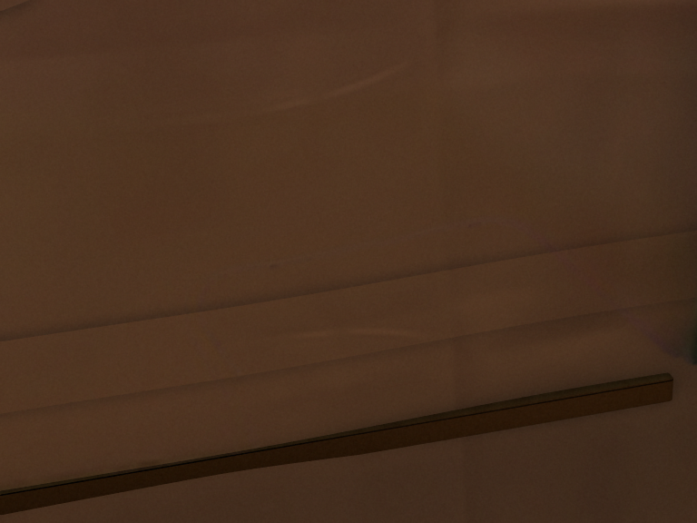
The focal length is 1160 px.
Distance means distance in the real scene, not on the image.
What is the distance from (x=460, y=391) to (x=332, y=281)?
0.410 ft

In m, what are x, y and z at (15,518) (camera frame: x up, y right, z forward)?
(-0.164, -0.212, 0.739)

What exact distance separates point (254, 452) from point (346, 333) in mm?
100

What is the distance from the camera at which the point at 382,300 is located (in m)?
0.739

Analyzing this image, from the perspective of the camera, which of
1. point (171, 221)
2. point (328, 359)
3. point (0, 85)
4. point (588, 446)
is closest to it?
point (0, 85)

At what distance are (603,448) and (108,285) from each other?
359 millimetres

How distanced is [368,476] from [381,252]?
0.517ft

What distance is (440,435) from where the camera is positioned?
2.557 ft

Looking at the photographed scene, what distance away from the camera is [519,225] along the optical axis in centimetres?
74.6

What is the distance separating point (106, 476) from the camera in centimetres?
74.2

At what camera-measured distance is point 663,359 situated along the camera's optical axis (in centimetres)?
80.3

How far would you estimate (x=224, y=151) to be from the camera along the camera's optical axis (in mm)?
680

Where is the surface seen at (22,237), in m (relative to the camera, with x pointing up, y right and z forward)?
(0.014, -0.191, 0.676)

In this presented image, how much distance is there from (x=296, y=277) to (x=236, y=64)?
0.139 m

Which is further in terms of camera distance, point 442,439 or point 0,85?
point 442,439

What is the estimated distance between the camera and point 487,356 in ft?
2.540

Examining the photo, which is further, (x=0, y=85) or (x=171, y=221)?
(x=171, y=221)

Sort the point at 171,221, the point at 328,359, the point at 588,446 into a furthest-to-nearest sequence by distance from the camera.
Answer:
the point at 588,446 → the point at 328,359 → the point at 171,221

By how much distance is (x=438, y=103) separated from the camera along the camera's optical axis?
704 millimetres

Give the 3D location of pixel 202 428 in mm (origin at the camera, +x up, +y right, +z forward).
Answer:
(-107, -94, 745)

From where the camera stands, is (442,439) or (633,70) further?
(442,439)

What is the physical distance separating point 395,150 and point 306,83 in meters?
0.071

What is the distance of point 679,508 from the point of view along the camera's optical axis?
84.3 centimetres
